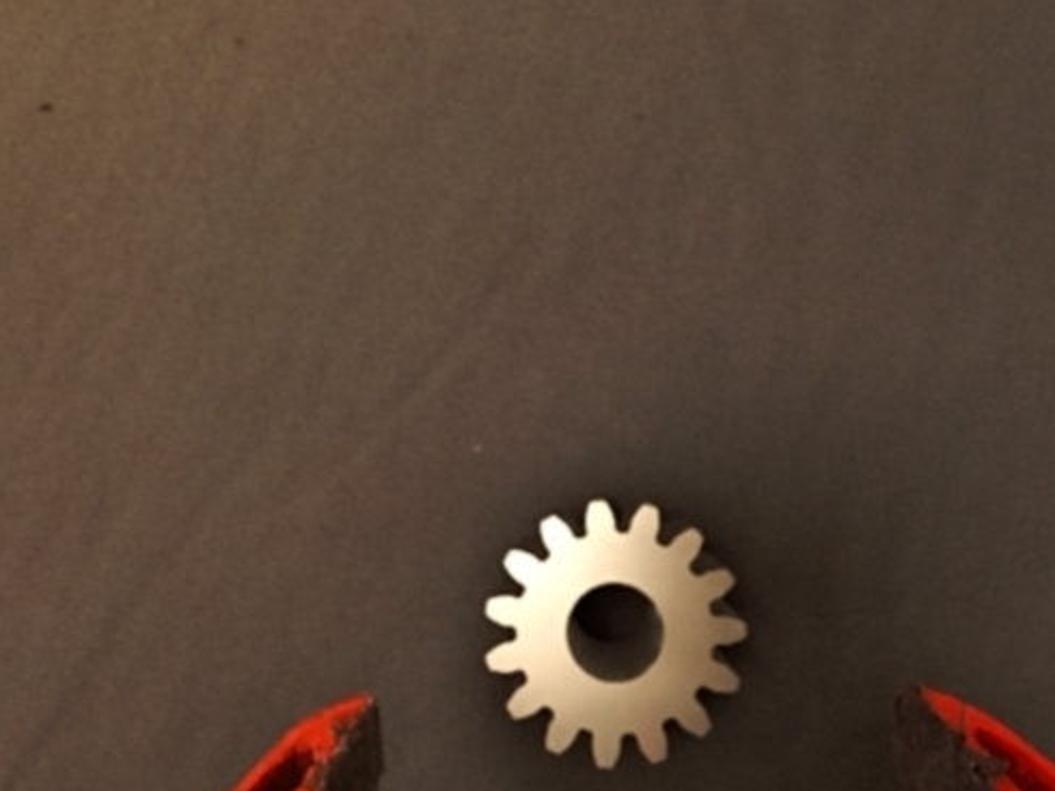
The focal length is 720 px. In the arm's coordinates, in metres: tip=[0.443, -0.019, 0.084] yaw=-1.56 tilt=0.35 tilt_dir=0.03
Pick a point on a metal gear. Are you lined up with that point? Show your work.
Metal gear: at (659, 658)
Spot straight below the gripper: (624, 701)
Gap right in the picture ≈ 0.006 m
Gap up in the picture ≈ 0.006 m
Picture right, in the arm's axes = (cos(yaw), sin(yaw)) = (cos(-1.56), sin(-1.56)) = (0.011, -1.000)
Picture up, in the arm's axes = (-sin(yaw), cos(yaw)) = (1.000, 0.011)
Move = gap right × picture right + gap up × picture up = 0.006 × (0.011, -1.000) + 0.006 × (1.000, 0.011) = (0.006, -0.006) m
Target = tip + move = (0.443, -0.019) + (0.006, -0.006) = (0.449, -0.025) m
Length of the move = √(0.006² + (-0.006)²) = 0.008 m
Lined up (within 0.02 m)? 0.008 < 0.02, so yes
